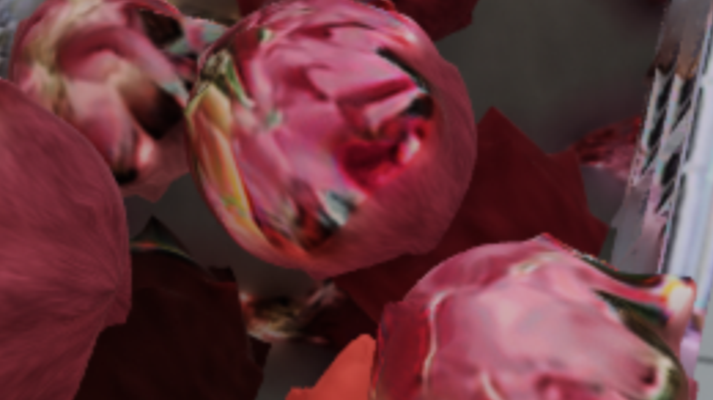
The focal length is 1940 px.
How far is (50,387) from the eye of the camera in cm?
56.9

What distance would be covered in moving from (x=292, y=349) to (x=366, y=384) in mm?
100

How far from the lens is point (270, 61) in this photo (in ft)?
2.068

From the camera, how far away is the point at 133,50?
673 mm

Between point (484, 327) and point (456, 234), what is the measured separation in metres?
0.112

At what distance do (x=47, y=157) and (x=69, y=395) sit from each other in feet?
0.238

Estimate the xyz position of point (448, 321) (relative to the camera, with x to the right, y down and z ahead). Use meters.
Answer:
(0.025, 0.034, 0.543)

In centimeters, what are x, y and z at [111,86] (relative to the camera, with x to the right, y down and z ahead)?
(-8.5, -3.9, 67.0)

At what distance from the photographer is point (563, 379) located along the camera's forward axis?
0.529 m

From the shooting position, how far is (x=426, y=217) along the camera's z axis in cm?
63.7

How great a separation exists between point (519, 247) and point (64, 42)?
0.659 feet

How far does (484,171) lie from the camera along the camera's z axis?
0.653 metres

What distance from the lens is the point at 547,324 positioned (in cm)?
53.4

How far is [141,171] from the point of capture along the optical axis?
2.218 ft

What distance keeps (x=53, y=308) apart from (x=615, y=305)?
0.158 m

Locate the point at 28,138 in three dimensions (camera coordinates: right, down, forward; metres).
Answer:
(-0.095, -0.018, 0.557)

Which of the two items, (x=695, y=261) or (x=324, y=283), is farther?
(x=324, y=283)

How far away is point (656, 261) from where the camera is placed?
25.84 inches
